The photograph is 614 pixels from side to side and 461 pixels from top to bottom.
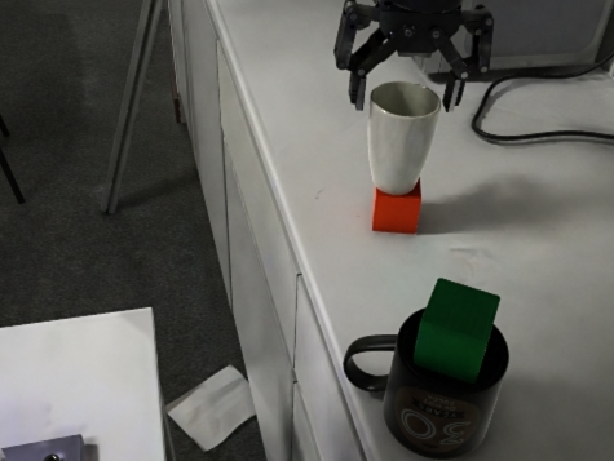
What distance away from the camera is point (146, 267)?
197.5cm

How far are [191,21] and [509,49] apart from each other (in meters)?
0.868

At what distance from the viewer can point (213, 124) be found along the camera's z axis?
1.466 m

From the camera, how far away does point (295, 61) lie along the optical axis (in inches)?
41.18

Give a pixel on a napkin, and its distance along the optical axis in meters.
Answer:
(222, 397), 1.641 meters

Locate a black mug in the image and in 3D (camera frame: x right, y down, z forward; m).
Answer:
(459,425), at (0.116, 0.149, 0.515)

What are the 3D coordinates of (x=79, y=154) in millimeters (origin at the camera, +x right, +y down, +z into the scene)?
(-750, -252, 2370)

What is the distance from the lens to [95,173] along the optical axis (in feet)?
7.523

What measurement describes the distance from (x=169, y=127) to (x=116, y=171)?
1.653 feet

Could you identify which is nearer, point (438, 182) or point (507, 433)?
point (507, 433)

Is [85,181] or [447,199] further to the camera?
[85,181]

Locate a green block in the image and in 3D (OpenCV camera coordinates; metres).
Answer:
(462, 313), at (0.112, 0.060, 0.490)

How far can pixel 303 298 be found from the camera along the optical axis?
0.781 meters

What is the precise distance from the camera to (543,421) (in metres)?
0.576

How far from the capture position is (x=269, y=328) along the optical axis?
108.9cm

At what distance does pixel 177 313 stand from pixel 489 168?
1183 millimetres

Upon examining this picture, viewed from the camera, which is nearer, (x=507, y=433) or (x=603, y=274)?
(x=507, y=433)

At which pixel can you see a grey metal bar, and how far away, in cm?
(150,20), 176.0 cm

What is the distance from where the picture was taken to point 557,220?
78.4cm

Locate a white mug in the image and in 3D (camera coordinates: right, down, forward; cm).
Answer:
(391, 127), at (8.1, -9.9, 66.0)

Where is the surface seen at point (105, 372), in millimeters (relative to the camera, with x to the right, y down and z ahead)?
(-224, 160, 793)

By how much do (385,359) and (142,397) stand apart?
296mm
